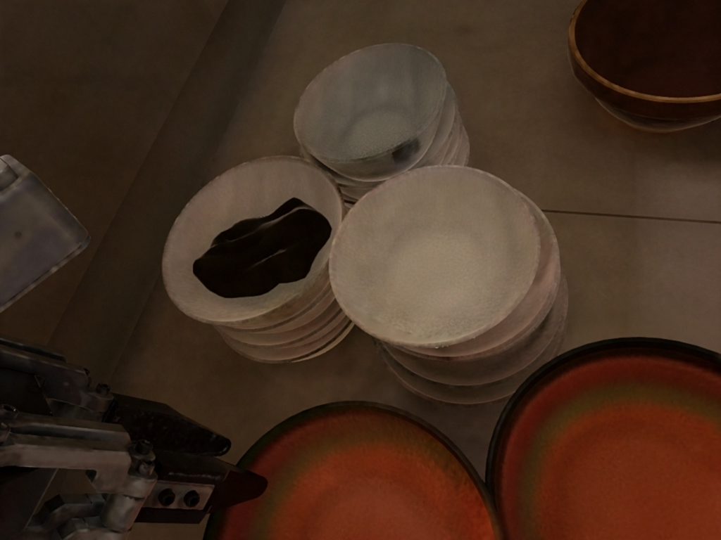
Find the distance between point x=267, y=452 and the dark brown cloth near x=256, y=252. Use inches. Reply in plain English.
About 6.3 inches.
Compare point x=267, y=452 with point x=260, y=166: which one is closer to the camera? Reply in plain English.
Point x=267, y=452 is in front.
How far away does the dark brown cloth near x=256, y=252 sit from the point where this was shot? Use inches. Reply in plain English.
I'd estimate 14.3 inches.
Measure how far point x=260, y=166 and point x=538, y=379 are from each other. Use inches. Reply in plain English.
Somewhere around 10.1 inches.
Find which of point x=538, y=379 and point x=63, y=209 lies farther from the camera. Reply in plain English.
The more distant is point x=538, y=379.
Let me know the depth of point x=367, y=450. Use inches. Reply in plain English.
I'd estimate 9.8 inches.
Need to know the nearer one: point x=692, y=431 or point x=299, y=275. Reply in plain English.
Going with point x=692, y=431.
